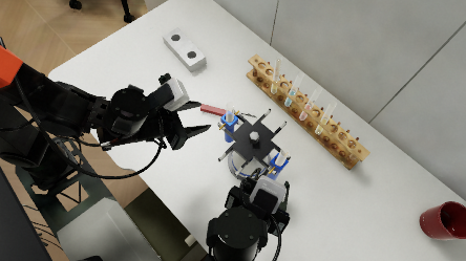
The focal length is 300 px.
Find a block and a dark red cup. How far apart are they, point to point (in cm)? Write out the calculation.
Block: at (192, 63), depth ~ 89.4 cm
Dark red cup: at (448, 227), depth ~ 73.4 cm
Offset in the image plane ~ 79.2 cm
Depth offset = 89.4 - 73.4 = 16.0 cm
Total distance = sqrt(offset in the image plane**2 + depth offset**2) = sqrt(79.2**2 + 16.0**2) = 80.8 cm
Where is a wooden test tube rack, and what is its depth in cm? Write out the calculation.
Pixel: (338, 146)
Edge pixels: (249, 58), (361, 161)
Apparent size = sqrt((361 - 249)**2 + (161 - 58)**2) = 152 px
Actual size ~ 40.5 cm
Distance from the camera = focal length * actual size / apparent size = 300 * 40.5 / 152 = 79.9 cm
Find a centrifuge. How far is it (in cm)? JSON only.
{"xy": [249, 157], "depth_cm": 64.6}
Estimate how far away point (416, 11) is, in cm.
56.5
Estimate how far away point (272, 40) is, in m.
0.964
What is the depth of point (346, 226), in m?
0.737
